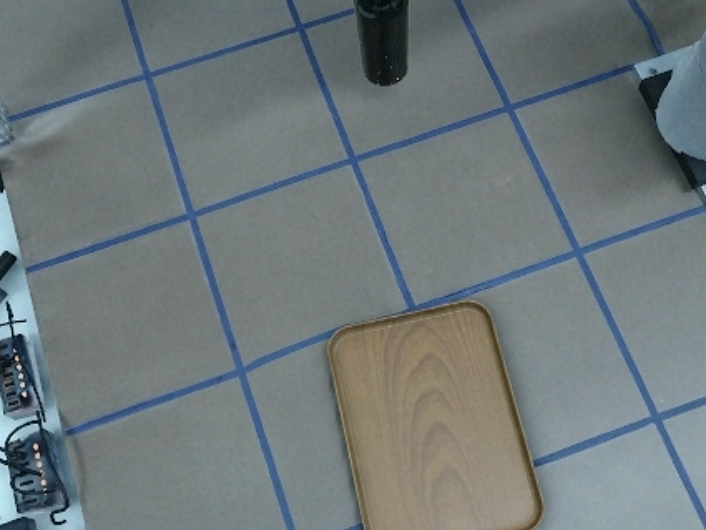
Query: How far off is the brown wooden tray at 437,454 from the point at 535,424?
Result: 13.0 centimetres
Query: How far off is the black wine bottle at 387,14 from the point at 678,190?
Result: 46.8 centimetres
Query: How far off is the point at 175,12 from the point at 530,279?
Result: 68.4 centimetres
